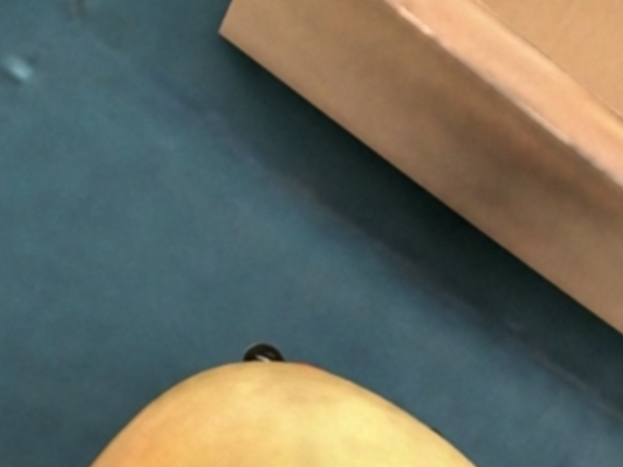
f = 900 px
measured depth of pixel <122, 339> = 26.9 centimetres.
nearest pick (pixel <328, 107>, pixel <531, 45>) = Pixel <531, 45>.
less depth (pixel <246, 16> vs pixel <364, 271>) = Pixel <246, 16>.
